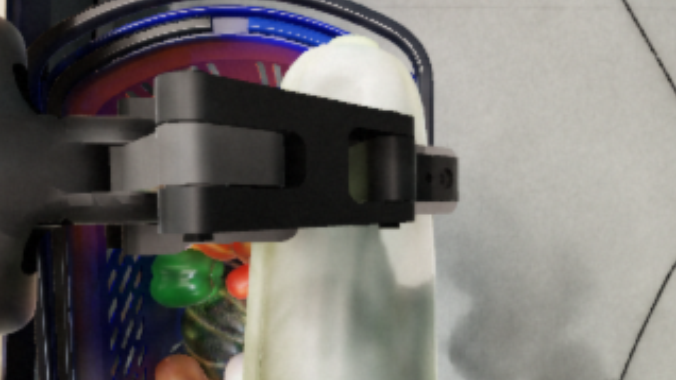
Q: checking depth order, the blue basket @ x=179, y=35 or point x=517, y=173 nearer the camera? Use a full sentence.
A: Of the blue basket @ x=179, y=35 and point x=517, y=173, the lower depth value goes to the blue basket @ x=179, y=35.
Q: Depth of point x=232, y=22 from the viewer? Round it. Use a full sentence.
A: In camera coordinates, point x=232, y=22 has a depth of 35cm.
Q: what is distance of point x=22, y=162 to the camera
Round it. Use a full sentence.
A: In camera coordinates, point x=22, y=162 has a depth of 7cm.
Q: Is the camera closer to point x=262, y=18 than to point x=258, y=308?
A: no
